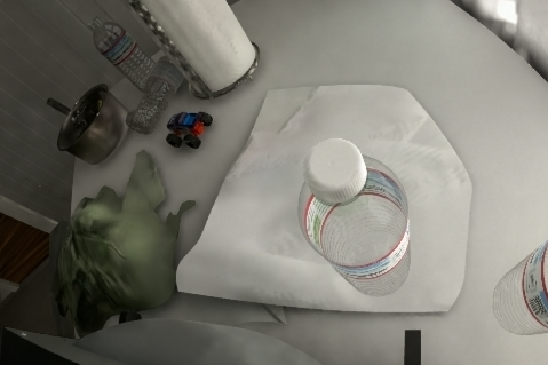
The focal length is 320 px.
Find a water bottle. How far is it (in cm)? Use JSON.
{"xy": [379, 228], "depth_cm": 15.4}
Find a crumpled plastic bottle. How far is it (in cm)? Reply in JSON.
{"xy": [153, 101], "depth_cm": 47.9}
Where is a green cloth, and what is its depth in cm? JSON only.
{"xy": [90, 282], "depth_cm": 40.0}
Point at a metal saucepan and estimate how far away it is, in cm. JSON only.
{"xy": [94, 149], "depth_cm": 49.4}
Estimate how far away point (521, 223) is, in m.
0.28
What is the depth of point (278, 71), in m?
0.46
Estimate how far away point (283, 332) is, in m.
0.32
